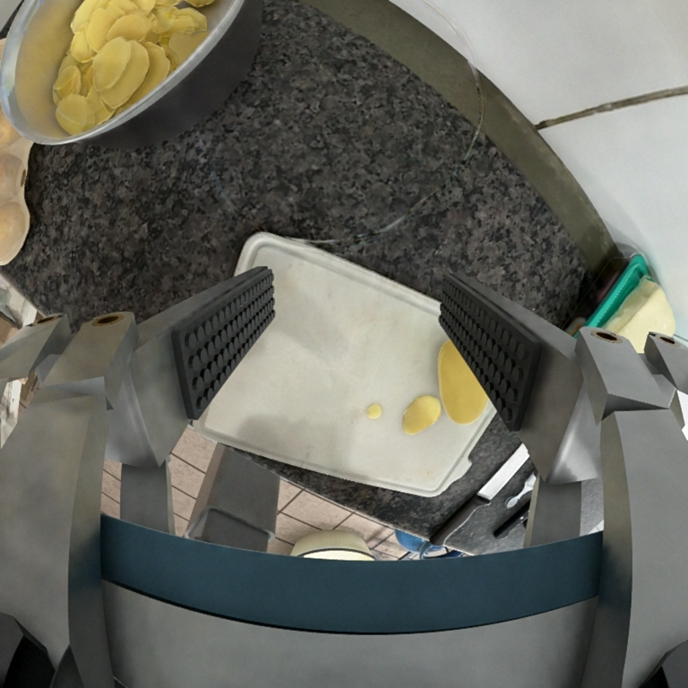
**Question:** Compute the depth of the plastic box near (613, 278) in camera coordinates. No need to be exact.
**Answer:** 33 cm.

**Question:** I'd like the distance from the camera to the yellow potato slice near (414, 424). No need to be exact.
**Answer:** 41 cm.

**Question:** Going by depth from the camera, is the large knife near (503, 476) the nearer one relative to the point at (644, 148)? True or false?
**Answer:** False.

**Question:** Find how much deeper the point at (266, 478) is than the point at (127, 465) in this image. No need to be exact.
**Answer:** 60 cm.

**Question:** Would you say the point at (236, 30) is behind the point at (560, 193), depth-wise, from the camera's view? True or false?
**Answer:** False.

